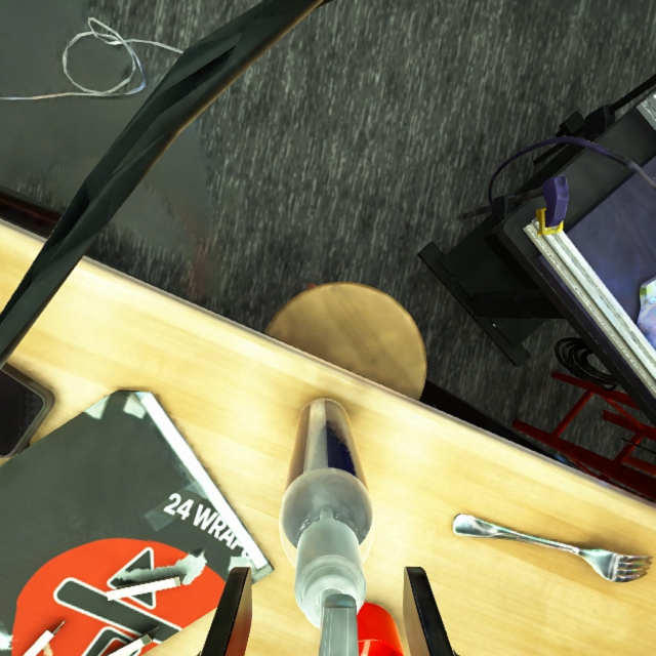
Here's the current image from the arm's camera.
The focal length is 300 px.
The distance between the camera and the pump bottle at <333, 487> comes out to 14.1 centimeters.
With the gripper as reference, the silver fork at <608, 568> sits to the right.
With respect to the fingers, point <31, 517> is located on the left.
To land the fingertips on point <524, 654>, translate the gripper 19.6 centimeters to the right, 24.2 centimeters down and 18.0 centimeters forward.
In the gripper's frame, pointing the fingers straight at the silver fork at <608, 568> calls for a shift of 26.3 centimeters to the right and 14.1 centimeters down.
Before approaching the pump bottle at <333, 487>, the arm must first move 0.3 centimeters to the right and 1.8 centimeters up.
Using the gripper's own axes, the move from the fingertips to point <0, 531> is 29.9 centimeters to the left, 10.1 centimeters down and 16.2 centimeters forward.
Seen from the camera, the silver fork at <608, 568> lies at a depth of 28.5 centimeters.
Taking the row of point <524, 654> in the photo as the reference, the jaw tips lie above it.
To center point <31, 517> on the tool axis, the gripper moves 27.2 centimeters to the left and 8.8 centimeters down.
